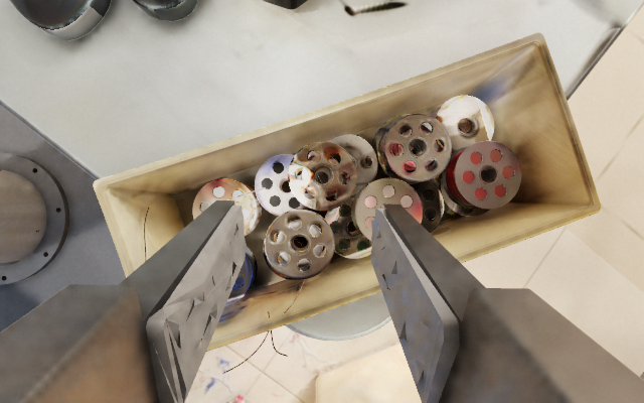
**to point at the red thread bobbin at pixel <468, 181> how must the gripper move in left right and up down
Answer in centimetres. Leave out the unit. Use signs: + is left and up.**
-6.1, 0.2

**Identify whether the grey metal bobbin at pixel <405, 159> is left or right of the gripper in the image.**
right

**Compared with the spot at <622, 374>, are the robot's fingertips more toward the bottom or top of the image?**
top

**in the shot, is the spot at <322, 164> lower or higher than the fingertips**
higher

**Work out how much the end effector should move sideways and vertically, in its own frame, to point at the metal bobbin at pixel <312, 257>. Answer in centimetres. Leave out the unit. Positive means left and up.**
-0.1, -2.3

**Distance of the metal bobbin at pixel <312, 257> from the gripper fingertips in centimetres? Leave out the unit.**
3.5

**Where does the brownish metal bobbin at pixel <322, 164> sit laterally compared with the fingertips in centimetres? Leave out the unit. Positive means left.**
-0.5

